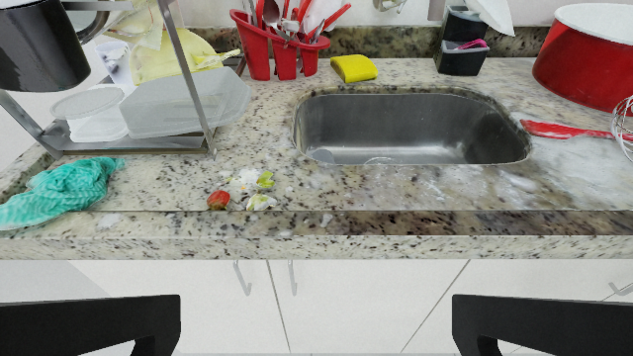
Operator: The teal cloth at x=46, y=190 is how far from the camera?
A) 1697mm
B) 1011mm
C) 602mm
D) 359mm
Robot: D
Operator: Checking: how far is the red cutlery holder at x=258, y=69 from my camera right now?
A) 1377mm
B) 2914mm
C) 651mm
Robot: C
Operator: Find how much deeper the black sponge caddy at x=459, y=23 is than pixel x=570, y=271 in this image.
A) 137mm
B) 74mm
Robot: A
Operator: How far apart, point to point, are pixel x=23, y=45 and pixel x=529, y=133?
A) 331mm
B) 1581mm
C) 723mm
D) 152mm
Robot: C
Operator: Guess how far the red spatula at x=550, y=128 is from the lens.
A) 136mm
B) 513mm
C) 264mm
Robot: B
